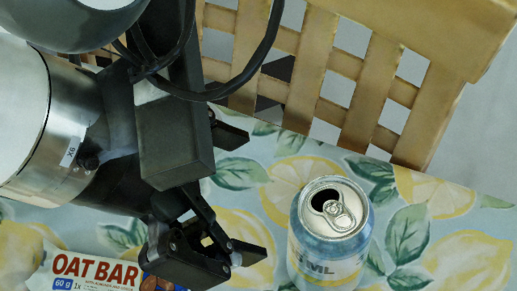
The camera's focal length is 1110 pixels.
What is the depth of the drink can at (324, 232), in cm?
84.6
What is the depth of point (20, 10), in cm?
51.8
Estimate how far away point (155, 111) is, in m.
0.622
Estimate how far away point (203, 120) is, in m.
0.624
